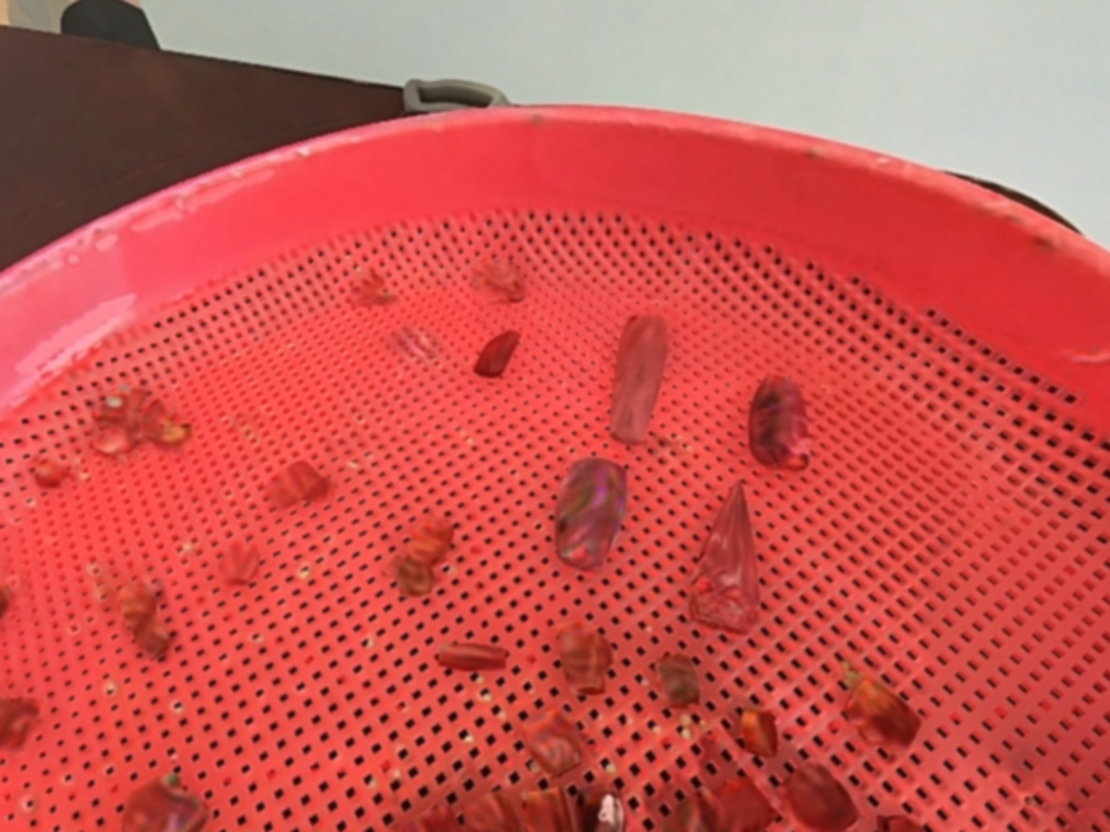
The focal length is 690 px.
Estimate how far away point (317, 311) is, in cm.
34.0
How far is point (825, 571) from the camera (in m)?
0.229
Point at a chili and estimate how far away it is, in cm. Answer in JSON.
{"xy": [633, 392], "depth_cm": 27.1}
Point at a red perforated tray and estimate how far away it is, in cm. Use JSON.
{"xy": [840, 211], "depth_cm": 28.6}
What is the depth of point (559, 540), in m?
0.235
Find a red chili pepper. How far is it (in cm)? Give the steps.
Pixel: (738, 599)
Opposite edges: (719, 631), (745, 498)
Span in the image = √((745 − 719)² + (631 − 498)²) = 136 px
True span ≈ 4.6 cm
Distance from the camera = focal length × true span ÷ span in the image = 690 × 4.6 ÷ 136 = 23.3 cm
